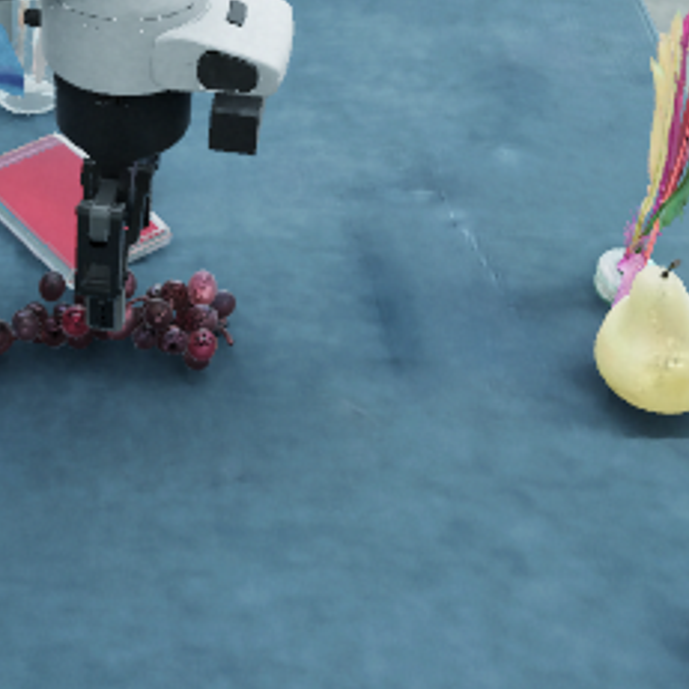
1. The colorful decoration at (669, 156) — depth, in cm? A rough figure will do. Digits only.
101
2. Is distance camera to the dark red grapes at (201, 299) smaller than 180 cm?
Yes.
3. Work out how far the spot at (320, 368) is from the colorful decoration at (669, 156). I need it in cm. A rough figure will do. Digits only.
25
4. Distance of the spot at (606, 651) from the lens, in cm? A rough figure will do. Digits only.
87
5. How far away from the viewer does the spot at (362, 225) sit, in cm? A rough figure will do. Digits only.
110
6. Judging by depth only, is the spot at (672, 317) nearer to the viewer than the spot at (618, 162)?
Yes.
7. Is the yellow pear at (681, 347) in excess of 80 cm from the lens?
Yes.
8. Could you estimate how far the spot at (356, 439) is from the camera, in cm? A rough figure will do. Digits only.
96
